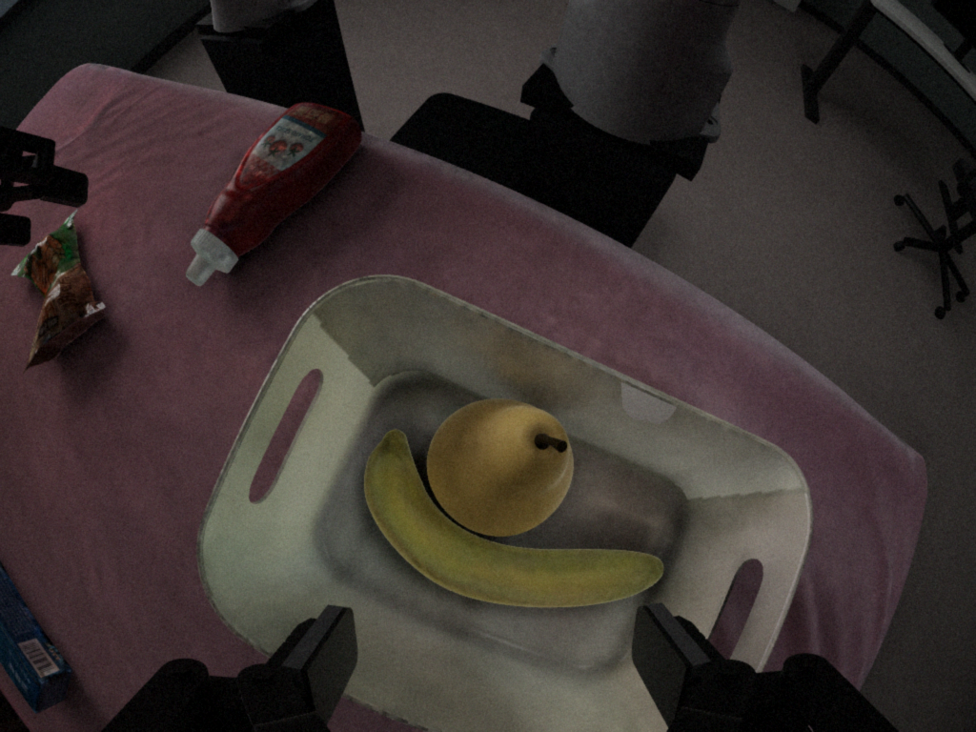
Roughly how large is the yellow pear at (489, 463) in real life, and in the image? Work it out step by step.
Physical size ~ 6.9 cm
Edges: (430, 444), (567, 489)
Apparent size = sqrt((567 - 430)**2 + (489 - 444)**2) = 144 px
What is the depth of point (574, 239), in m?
0.30
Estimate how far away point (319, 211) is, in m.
0.30
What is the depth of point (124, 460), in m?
0.24
